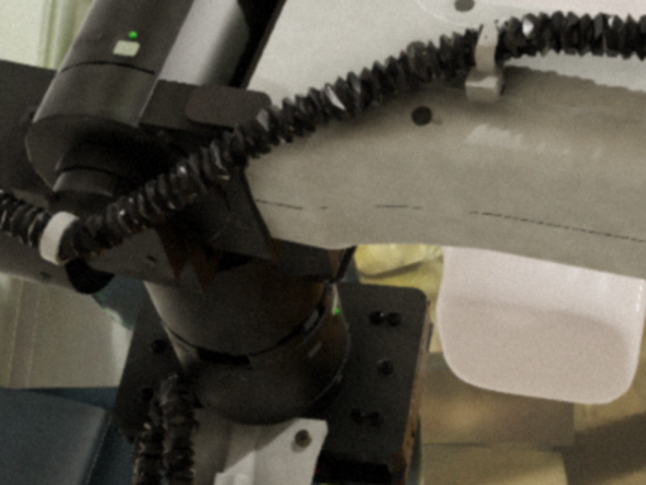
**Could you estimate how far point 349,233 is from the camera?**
16.8 inches

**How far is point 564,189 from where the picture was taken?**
15.3 inches

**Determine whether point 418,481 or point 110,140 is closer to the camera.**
Point 110,140

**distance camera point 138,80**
16.3 inches

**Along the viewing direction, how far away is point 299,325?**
20.9 inches

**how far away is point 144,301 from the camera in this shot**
23.5 inches

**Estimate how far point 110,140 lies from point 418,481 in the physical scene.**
16.8 inches

